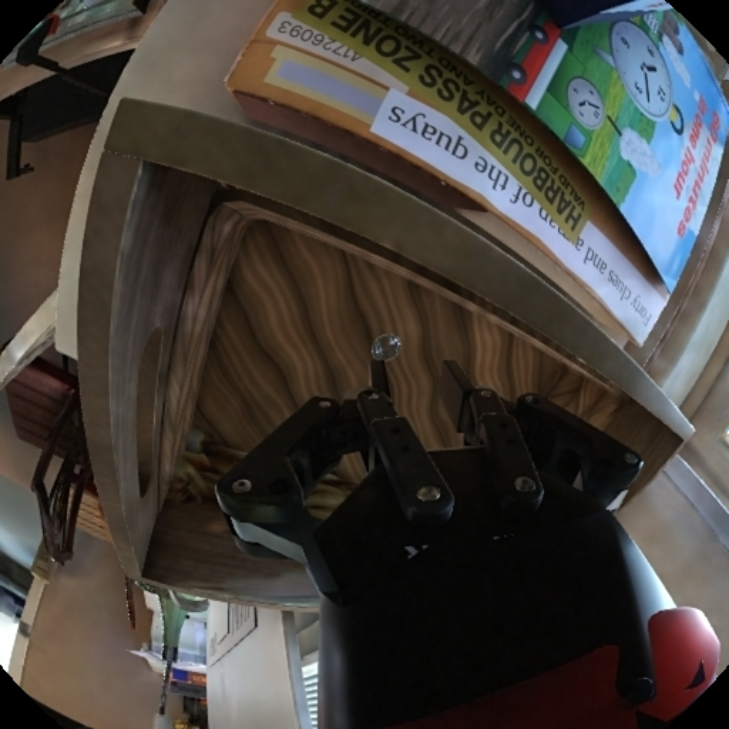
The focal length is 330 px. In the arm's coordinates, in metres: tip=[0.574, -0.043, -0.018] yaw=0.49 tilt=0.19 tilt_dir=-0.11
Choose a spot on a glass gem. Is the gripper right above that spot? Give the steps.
Glass gem: pixel (380, 346)
Where the gripper would land: (398, 353)
Error right in the picture ≈ -0.012 m
Error up in the picture ≈ 0.007 m
Picture right, in the arm's axes = (cos(yaw), sin(yaw)) = (cos(0.49), sin(0.49)) = (0.882, 0.471)
Picture up, in the arm's axes = (-sin(yaw), cos(yaw)) = (-0.471, 0.882)
Move = error right · picture right + error up · picture up = -0.012 · (0.882, 0.471) + 0.007 · (-0.471, 0.882) = (-0.014, 0.001) m
Target = tip + move = (0.574, -0.043) + (-0.014, 0.001) = (0.560, -0.042) m
Distance to move = √((-0.014)² + 0.001²) = 0.014 m
Lined up (within 0.02 m)? 0.014 < 0.02, so yes
